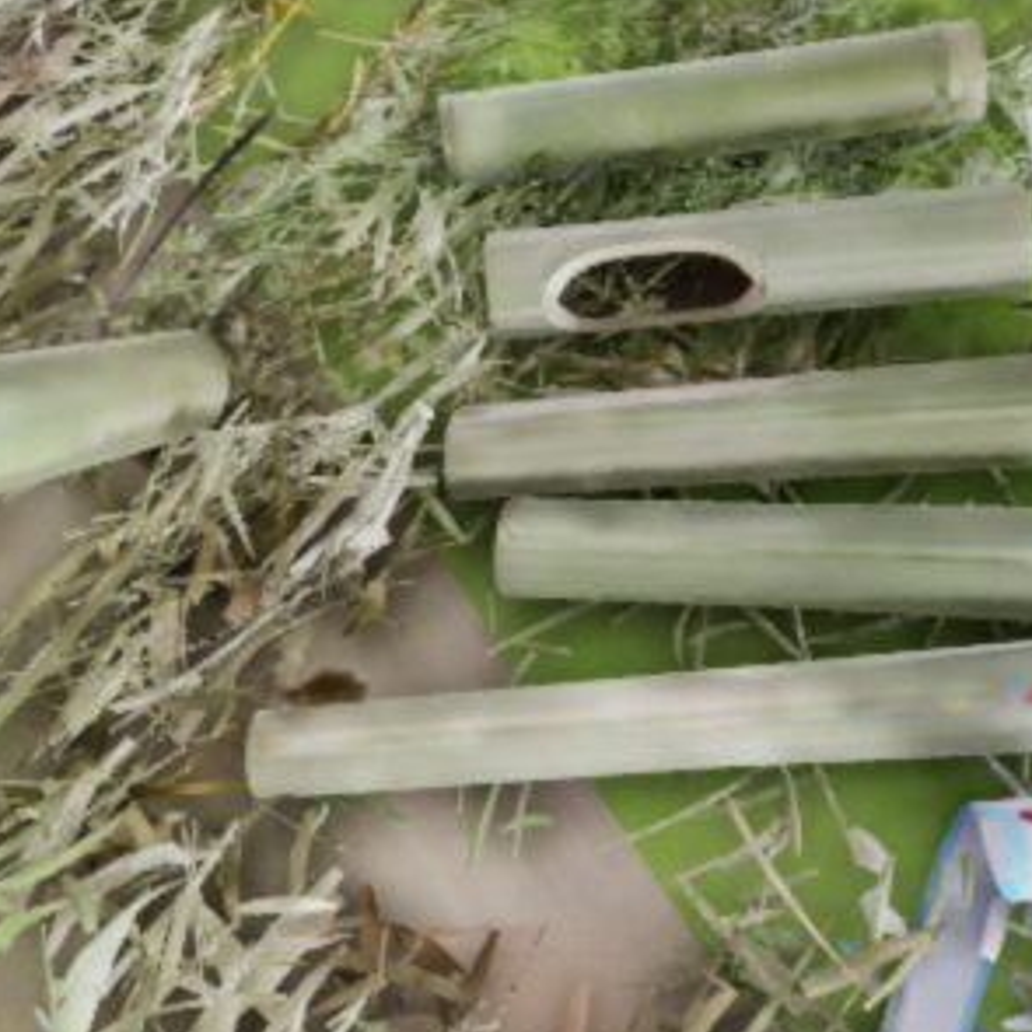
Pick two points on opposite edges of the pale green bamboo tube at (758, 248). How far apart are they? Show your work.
True size ≈ 3.4 cm
Opposite edges: (755, 206), (765, 314)
Apparent size = √((765 - 755)² + (314 - 206)²) = 108 px
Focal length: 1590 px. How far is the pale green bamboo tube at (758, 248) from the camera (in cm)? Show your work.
Distance from the camera = focal length × true size / apparent size = 1590 × 3.4 / 108 = 50.1 cm
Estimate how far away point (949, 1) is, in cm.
56.2
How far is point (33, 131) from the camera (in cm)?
57.8
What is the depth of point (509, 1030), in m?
0.44
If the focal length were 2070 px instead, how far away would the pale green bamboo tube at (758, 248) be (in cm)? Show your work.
Distance from the camera = focal length × true size / apparent size = 2070 × 3.4 / 108 = 65.2 cm
